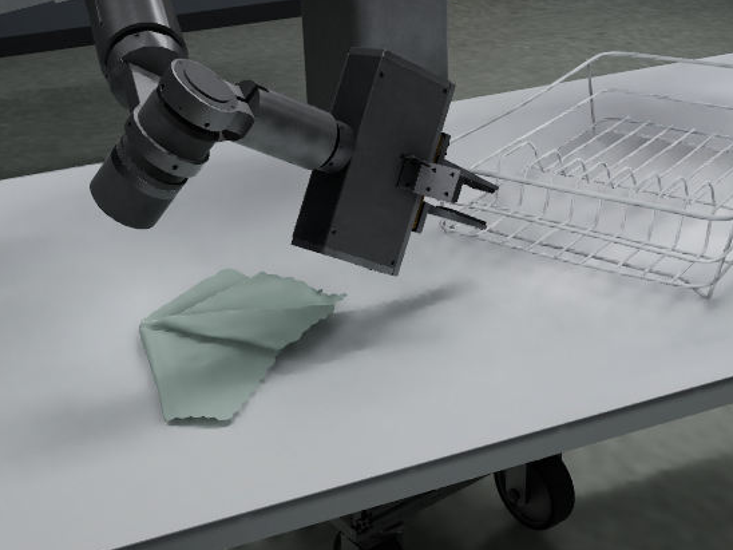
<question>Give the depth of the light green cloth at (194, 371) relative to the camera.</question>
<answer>I'd say 0.89 meters.</answer>
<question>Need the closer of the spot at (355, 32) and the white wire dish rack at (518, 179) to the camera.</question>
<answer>The white wire dish rack at (518, 179) is in front.</answer>
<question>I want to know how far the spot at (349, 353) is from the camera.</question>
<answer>Close to 0.92 meters.</answer>
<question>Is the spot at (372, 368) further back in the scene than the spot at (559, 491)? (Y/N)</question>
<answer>N</answer>
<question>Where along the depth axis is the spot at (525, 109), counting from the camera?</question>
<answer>Looks like 1.45 meters.</answer>
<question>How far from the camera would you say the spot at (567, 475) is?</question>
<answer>I'd say 1.80 meters.</answer>
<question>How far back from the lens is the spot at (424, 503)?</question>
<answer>That's 1.55 meters.</answer>
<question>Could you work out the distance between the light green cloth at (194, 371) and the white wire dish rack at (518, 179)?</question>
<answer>About 0.33 meters apart.</answer>
